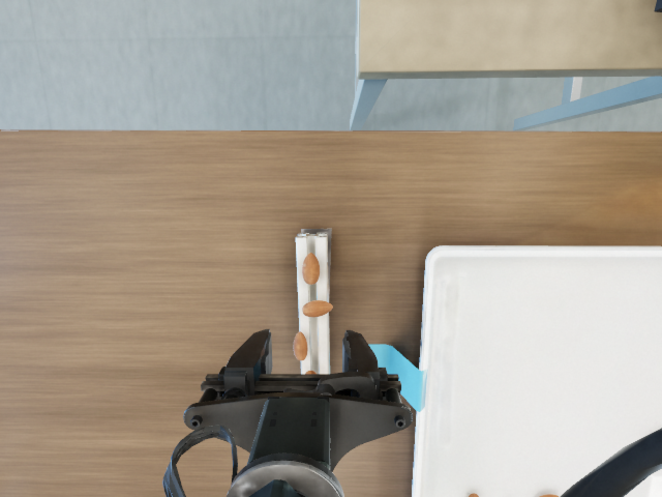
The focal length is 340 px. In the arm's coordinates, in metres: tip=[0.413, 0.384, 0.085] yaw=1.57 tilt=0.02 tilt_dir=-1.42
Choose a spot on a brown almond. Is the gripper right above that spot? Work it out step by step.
Brown almond: pixel (310, 262)
Where the gripper would land: (310, 331)
Error right in the picture ≈ 0.002 m
Error up in the picture ≈ 0.053 m
Picture right, in the arm's axes = (cos(yaw), sin(yaw)) = (cos(1.57), sin(1.57)) = (0.001, 1.000)
Picture up, in the arm's axes = (-sin(yaw), cos(yaw)) = (-1.000, 0.001)
Move = error right * picture right + error up * picture up = 0.002 * (0.001, 1.000) + 0.053 * (-1.000, 0.001) = (-0.053, 0.002) m
New position = tip + move = (0.413, 0.384) + (-0.053, 0.002) = (0.360, 0.386) m
Length of the move = sqrt((-0.053)^2 + 0.002^2) = 0.053 m
Lined up (within 0.02 m)? 0.053 >= 0.02, so no
